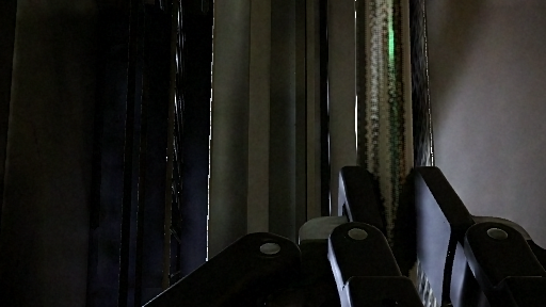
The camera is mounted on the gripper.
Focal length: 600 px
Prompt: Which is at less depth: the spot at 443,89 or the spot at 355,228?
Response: spot at 355,228

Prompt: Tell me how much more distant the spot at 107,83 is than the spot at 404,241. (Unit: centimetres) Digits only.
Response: 46.2

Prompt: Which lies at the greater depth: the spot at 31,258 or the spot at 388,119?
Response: spot at 31,258

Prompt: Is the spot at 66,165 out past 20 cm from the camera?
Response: Yes

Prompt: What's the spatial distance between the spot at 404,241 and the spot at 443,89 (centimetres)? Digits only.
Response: 18.9

